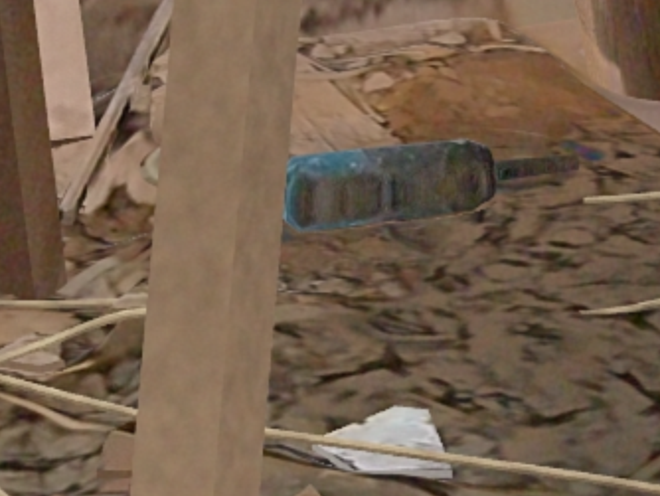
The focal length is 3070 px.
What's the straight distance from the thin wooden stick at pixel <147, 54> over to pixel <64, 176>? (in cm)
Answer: 16 centimeters
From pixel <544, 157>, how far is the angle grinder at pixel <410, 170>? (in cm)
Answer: 11 centimeters
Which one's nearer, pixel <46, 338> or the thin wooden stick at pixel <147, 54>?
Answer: pixel <46, 338>
